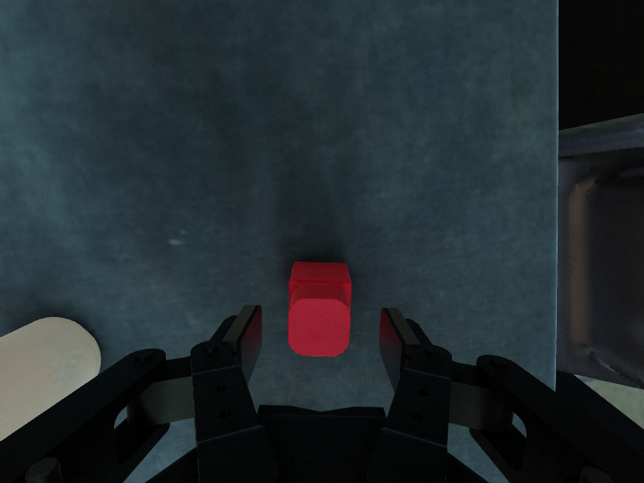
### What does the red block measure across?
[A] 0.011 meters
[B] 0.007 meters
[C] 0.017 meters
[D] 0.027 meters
[D]

